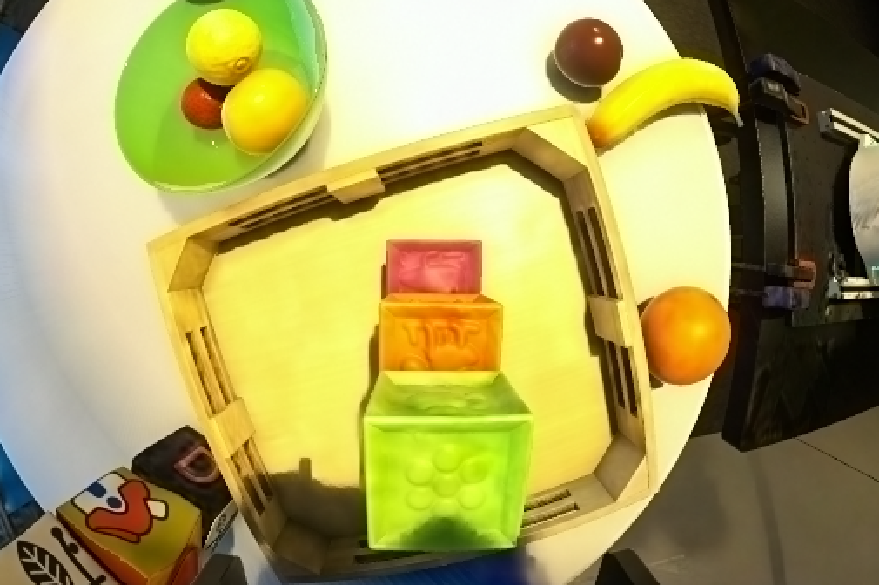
Input: Is the gripper more to the left than the yellow lemon at pixel <234, 42> is?
(A) Yes (B) No
Output: B
Input: The gripper must shift which way to line up with the green block at pixel <460, 457>, left or right?
(A) right (B) left
Output: A
Input: Relative to the claw's center line in the wrist camera, how far up or down is the green block at pixel <460, 457>, in mm?
Output: 14 mm up.
Input: Camera view: the orange block at pixel <453, 322> left or right of the gripper?
(A) right (B) left
Output: A
